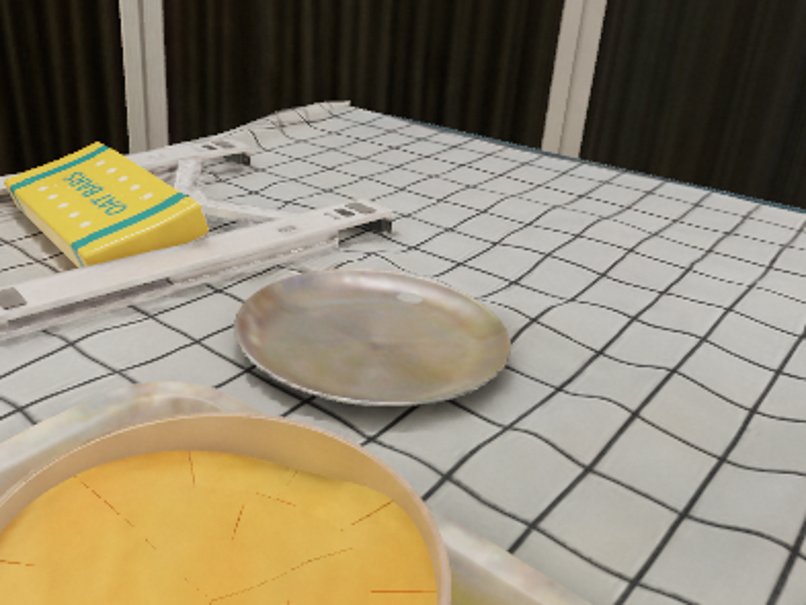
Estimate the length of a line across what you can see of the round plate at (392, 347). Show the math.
Real size: about 13.8 cm
Opposite edges: (235, 337), (508, 337)
Size in pixels = 508 - 235 = 273 px
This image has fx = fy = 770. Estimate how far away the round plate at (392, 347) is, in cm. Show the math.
Depth = focal length * real size / size in pixels = 770 * 13.8 / 273 = 38.9 cm
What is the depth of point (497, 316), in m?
0.41
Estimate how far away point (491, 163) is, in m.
0.71
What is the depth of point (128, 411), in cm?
30.8
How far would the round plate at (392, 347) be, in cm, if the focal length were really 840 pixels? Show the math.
Depth = focal length * real size / size in pixels = 840 * 13.8 / 273 = 42.5 cm
